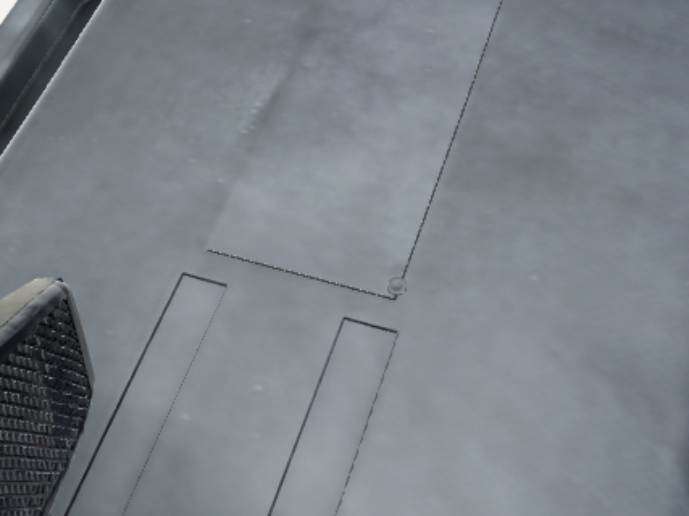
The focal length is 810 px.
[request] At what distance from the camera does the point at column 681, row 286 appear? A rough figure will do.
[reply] about 16 centimetres
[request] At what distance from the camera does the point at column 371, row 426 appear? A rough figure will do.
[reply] about 15 centimetres
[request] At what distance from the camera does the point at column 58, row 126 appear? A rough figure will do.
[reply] about 20 centimetres
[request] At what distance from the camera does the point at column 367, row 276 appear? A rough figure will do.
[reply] about 17 centimetres
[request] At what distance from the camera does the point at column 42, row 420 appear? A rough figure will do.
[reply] about 12 centimetres
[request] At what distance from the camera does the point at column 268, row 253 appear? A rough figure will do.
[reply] about 17 centimetres
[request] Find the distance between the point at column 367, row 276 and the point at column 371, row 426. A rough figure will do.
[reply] about 3 centimetres
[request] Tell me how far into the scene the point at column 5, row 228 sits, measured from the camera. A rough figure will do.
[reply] about 19 centimetres
